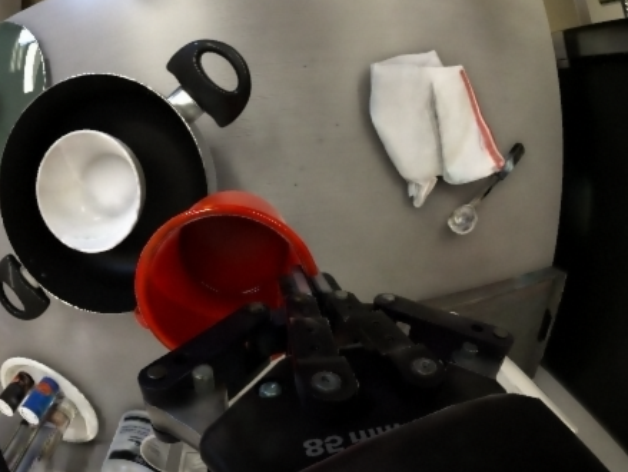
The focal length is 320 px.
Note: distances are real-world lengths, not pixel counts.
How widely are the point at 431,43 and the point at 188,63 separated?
32.2 cm

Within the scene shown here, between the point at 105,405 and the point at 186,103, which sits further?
the point at 105,405

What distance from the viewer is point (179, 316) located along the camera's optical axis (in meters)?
0.169

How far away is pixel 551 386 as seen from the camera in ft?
1.792

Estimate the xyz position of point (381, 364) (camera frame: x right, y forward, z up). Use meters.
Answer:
(0.019, 0.083, -0.035)

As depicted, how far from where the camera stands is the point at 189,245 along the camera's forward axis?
0.697 ft

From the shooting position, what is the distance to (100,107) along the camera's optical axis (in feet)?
0.969

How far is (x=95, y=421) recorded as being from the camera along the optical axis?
0.410 meters

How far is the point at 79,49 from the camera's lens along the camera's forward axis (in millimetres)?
274

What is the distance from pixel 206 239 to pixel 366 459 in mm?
200

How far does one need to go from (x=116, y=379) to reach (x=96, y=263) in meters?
0.219

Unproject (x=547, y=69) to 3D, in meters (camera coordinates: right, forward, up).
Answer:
(0.422, 0.406, 0.280)

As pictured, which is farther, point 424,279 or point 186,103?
point 424,279

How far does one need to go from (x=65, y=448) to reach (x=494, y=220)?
0.903 metres

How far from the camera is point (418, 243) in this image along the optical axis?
0.438 metres

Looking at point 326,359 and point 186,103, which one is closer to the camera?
point 326,359

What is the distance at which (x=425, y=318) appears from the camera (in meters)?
0.111
